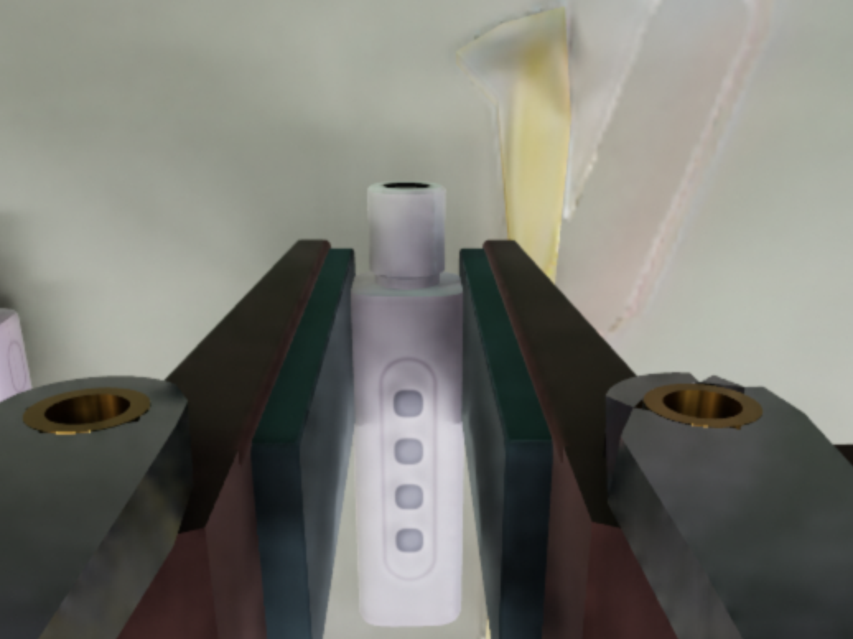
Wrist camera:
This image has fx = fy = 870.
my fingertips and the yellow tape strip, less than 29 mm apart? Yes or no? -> No.
